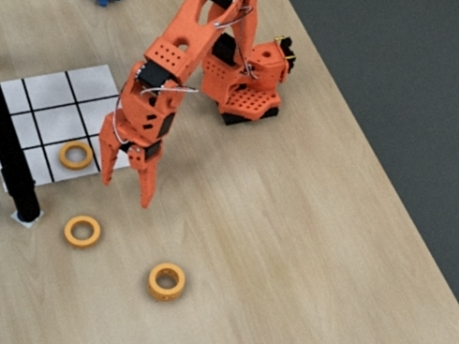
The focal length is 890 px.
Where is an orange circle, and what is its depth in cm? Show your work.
Pixel: (76, 165)
Edges: (59, 155), (92, 155)
Size in pixels = 92 − 59 = 33 px
Physical size ≈ 4.2 cm
Depth = focal length × physical size ÷ size in pixels = 890 × 4.2 ÷ 33 = 113.3 cm
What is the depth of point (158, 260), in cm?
109.6
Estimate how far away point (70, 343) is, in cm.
100.7
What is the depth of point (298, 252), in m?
1.144
